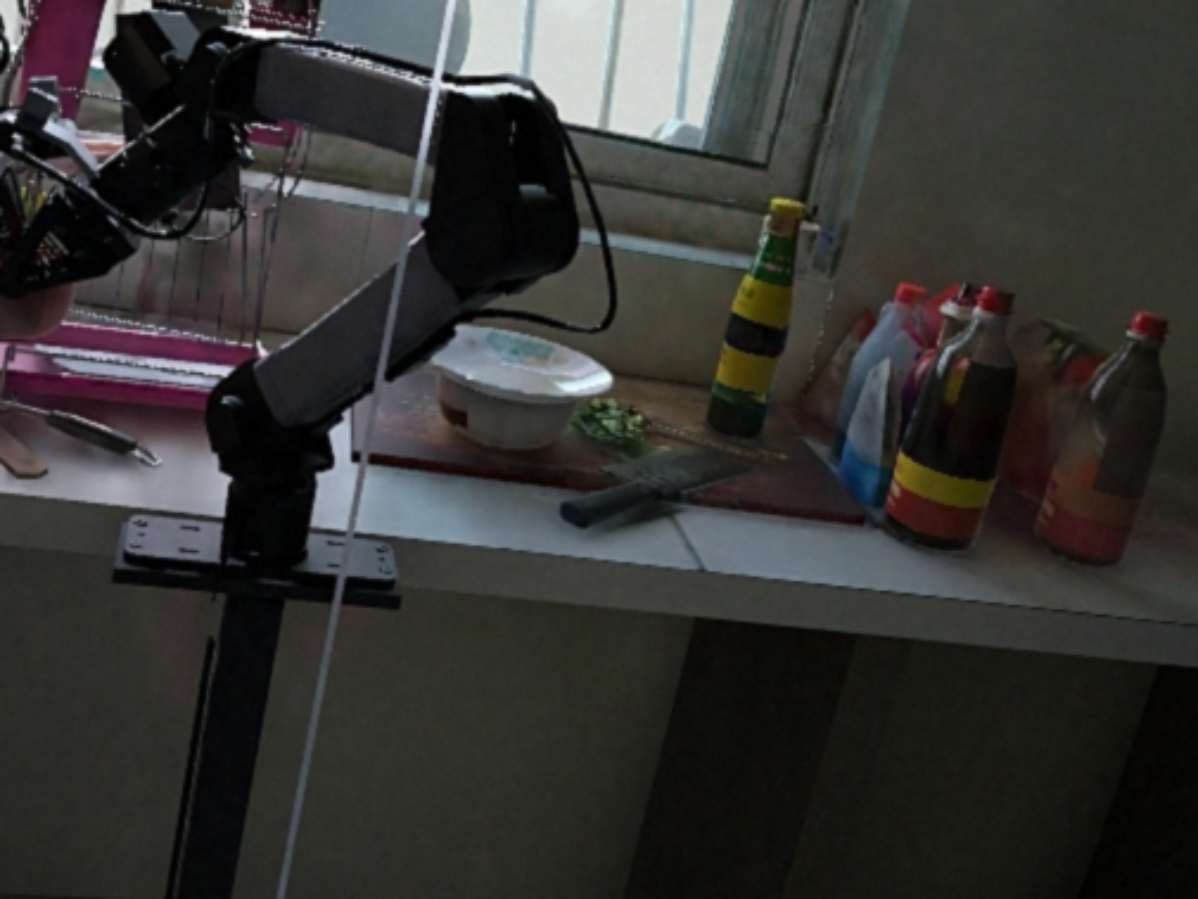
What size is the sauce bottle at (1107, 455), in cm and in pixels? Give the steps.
True size ≈ 27.1 cm
Opposite edges: (1073, 561), (1153, 313)
Size in pixels = √((1153 − 1073)² + (561 − 313)²) = 261 px
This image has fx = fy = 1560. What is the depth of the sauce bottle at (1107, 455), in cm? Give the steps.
Depth = focal length × true size ÷ size in pixels = 1560 × 27.1 ÷ 261 = 162.0 cm
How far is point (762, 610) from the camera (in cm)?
141.8
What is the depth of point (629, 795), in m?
2.072
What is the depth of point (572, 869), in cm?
208.6
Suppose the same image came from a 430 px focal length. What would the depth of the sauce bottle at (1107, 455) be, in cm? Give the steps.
Depth = focal length × true size ÷ size in pixels = 430 × 27.1 ÷ 261 = 44.6 cm
